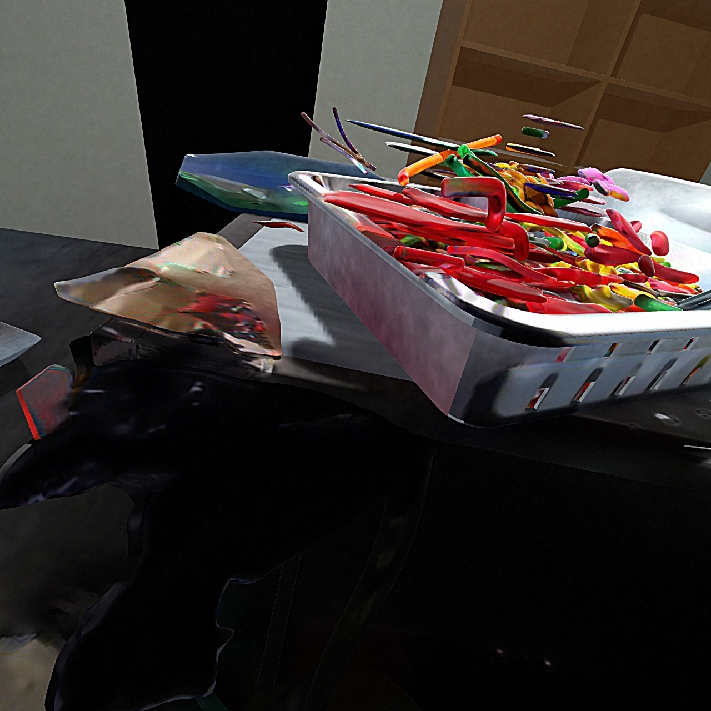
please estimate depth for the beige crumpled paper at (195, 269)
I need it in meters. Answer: Maybe 0.334 m.
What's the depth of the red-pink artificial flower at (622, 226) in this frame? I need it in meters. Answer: Somewhere near 0.242 m.
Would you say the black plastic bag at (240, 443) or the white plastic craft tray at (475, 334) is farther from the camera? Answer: Farther: the black plastic bag
